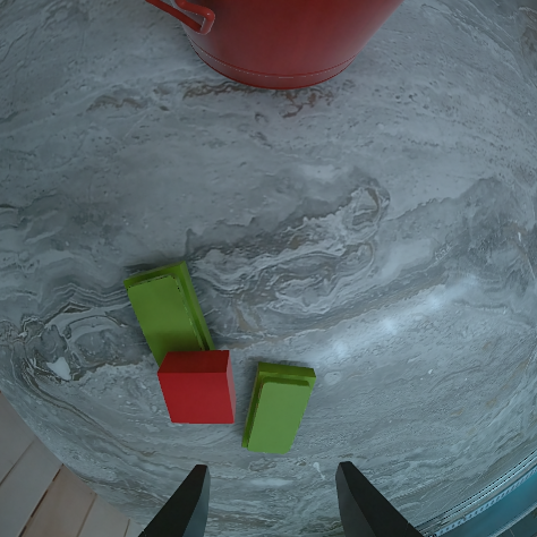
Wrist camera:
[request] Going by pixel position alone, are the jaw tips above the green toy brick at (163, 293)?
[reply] No.
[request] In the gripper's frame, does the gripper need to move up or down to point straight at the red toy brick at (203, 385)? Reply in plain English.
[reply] Go up.
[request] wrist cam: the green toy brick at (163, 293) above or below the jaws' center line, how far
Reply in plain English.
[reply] 4.8 cm up.
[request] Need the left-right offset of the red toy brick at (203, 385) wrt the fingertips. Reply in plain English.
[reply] Roughly 3.0 cm left.
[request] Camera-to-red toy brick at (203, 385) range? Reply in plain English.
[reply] Approximately 11.9 cm.
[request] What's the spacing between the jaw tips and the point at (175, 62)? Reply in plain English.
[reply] 18.3 cm.
